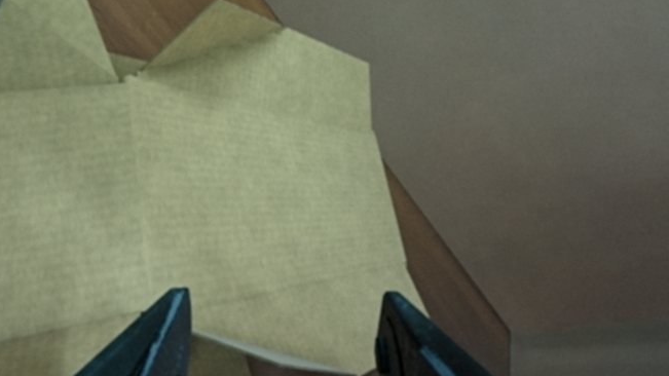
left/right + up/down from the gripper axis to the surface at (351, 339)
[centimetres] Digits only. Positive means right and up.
(4.0, -14.9)
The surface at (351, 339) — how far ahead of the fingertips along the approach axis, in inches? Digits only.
5.2
